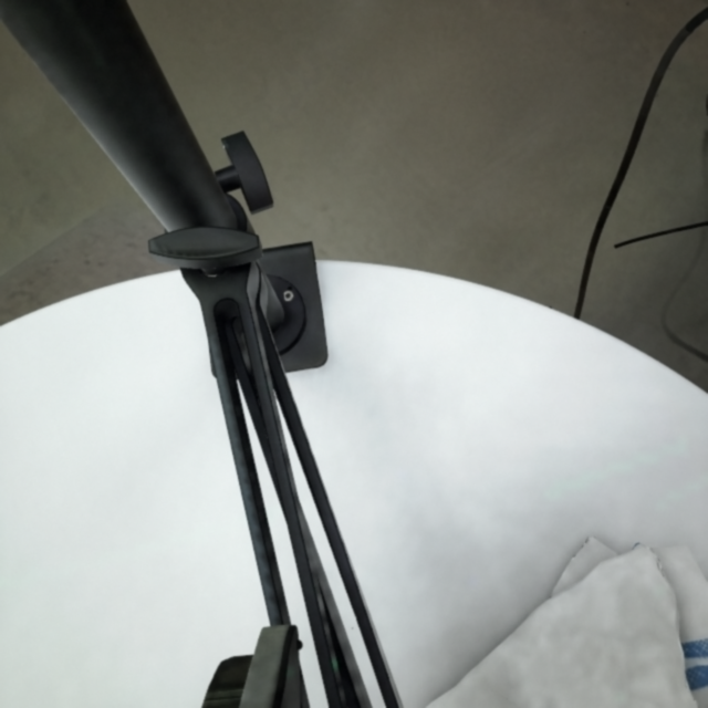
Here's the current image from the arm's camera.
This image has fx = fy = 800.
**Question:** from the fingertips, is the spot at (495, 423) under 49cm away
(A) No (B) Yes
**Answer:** B

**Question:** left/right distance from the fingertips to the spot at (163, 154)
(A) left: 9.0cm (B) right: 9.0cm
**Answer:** A

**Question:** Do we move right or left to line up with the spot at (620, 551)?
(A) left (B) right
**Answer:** B

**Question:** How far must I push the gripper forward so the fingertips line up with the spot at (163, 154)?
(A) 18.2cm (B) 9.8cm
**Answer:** B

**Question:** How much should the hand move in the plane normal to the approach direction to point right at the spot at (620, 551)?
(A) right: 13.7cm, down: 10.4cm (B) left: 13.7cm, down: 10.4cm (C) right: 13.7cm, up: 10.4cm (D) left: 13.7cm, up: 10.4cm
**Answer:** A

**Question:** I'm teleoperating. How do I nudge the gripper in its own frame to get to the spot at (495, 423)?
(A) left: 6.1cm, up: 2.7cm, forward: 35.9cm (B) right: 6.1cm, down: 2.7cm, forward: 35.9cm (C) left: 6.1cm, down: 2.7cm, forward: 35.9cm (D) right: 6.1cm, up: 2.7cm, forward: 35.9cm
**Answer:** B

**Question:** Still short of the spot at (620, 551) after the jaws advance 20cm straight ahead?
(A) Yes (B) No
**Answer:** A

